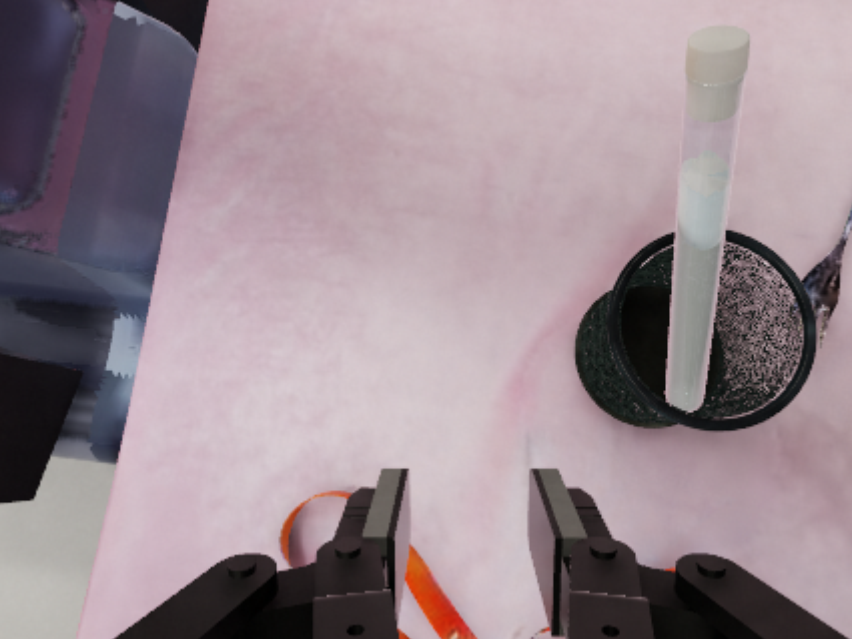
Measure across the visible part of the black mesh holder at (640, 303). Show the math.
Actual size ≈ 12.5 cm
Edges: (577, 331), (817, 331)
Size in pixels = 817 − 577 = 240 px
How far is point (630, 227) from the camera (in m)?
0.407
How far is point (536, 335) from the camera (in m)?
0.394
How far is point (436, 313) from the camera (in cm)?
39.8
